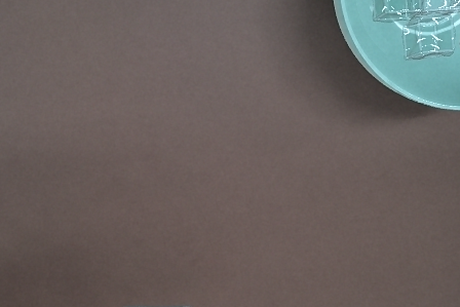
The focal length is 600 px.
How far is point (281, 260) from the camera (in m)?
0.380
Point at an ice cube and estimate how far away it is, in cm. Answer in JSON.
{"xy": [439, 37], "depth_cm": 32.5}
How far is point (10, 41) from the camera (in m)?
0.353
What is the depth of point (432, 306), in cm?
38.8
